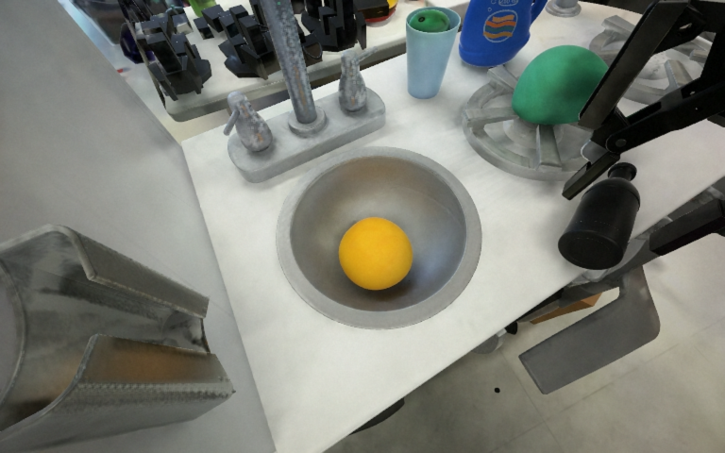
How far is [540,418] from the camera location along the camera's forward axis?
2.821ft

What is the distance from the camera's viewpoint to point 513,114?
24.4 centimetres

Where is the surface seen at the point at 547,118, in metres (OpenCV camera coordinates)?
(0.153, -0.089, 0.226)

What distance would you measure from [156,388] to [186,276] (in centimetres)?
9.9

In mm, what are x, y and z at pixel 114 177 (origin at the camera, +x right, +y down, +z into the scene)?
(-124, -24, 137)

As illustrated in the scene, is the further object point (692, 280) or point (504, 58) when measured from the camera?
point (692, 280)

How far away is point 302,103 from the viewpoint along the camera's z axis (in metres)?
0.235

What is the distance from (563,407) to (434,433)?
419 mm

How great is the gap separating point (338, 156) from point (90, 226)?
0.610ft

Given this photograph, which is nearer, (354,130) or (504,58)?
(354,130)

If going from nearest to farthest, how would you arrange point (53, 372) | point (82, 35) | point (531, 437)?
point (53, 372)
point (82, 35)
point (531, 437)

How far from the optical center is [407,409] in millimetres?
890

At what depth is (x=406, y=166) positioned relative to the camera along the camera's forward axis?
25.8 cm

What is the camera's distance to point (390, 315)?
0.610ft

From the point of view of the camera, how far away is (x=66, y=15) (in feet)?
0.586

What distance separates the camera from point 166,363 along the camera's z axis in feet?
0.255

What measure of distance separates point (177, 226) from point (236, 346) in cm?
8.7
